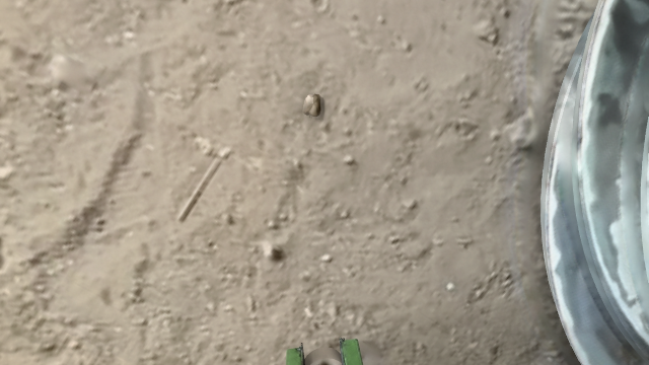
**Question:** Report the depth value at the stone at x=314, y=99. Report lengths in inches. Roughly is fine.
**Answer:** 7

**Question:** Check whether the distance from the camera to pixel x=585, y=194 is below 3 inches. (yes/no)
**Answer:** No

**Question:** Give me the depth of pixel x=607, y=153. Report lengths in inches. Roughly is fine.
**Answer:** 7

**Question:** In this picture, how far from the camera is pixel x=587, y=39, in inches? Roughly is fine.
**Answer:** 6

**Question:** Estimate how far from the lens pixel x=590, y=151 is. Report lengths in inches. Roughly is fine.
**Answer:** 6

**Question:** Estimate the camera's range to pixel x=570, y=185. Report lengths in inches. Roughly is fine.
**Answer:** 7

